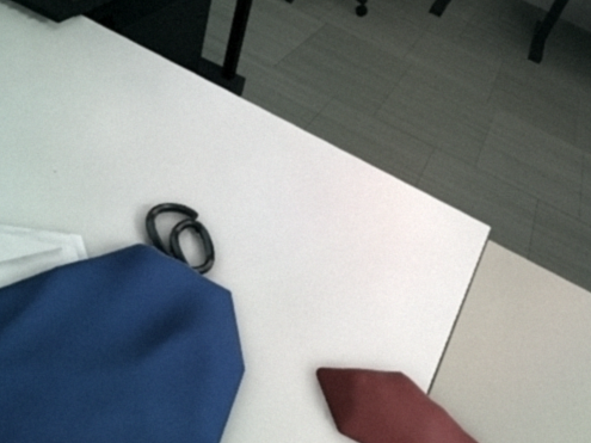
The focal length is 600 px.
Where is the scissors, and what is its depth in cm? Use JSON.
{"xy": [170, 208], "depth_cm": 57.9}
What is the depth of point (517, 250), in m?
1.986
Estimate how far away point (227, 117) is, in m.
0.729
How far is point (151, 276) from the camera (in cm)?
49.1
